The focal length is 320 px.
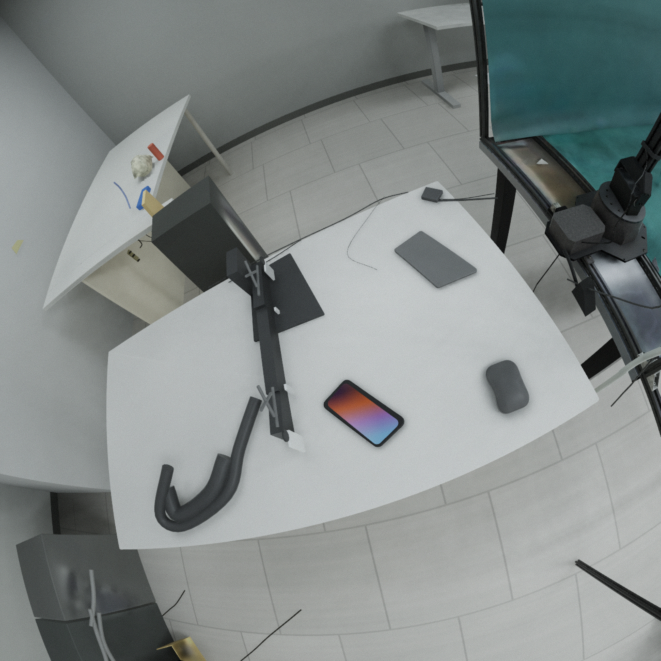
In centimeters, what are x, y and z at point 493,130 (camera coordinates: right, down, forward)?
(45.4, -55.6, 69.8)

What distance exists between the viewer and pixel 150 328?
2.934ft

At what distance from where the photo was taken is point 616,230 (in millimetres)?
472

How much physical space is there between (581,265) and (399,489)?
59.8 centimetres

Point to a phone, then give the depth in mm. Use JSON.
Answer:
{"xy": [354, 408], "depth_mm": 599}

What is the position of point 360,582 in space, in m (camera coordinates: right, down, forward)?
(0.119, 1.012, 1.023)

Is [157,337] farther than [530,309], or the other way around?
[157,337]

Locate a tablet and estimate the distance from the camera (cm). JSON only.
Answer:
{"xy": [426, 251], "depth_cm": 68.7}

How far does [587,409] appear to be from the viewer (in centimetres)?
100.1

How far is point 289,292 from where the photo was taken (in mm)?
760

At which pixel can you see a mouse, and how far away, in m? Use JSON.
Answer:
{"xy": [514, 397], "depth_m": 0.487}

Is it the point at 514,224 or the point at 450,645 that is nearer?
the point at 450,645

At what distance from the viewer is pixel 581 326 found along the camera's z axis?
1133 mm

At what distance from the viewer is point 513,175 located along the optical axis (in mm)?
685

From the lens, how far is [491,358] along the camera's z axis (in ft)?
1.837

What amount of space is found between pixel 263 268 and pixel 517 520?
1.251 metres

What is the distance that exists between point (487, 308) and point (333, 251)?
38.7 centimetres

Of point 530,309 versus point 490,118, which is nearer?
point 530,309

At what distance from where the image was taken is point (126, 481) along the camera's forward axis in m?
0.706

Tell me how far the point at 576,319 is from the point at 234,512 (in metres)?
1.477
